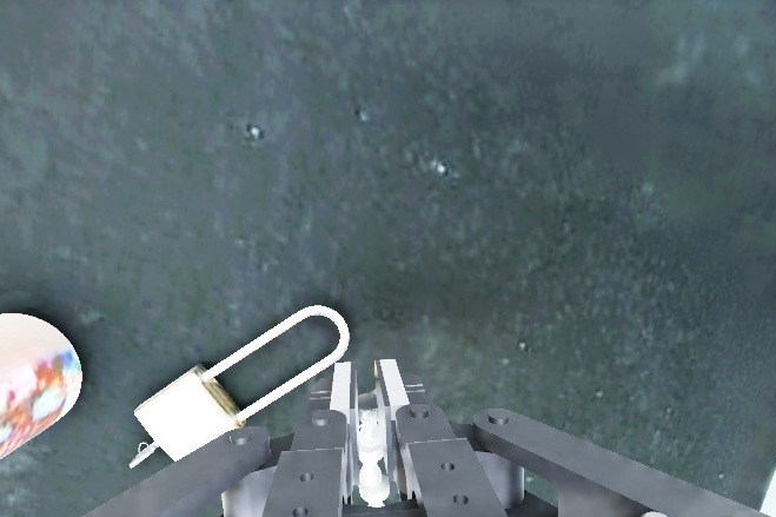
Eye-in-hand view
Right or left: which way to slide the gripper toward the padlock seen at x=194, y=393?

left

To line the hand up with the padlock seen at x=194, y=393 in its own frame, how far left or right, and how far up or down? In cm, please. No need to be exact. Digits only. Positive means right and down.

-8, 3

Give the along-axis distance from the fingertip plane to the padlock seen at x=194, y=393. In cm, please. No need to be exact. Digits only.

7

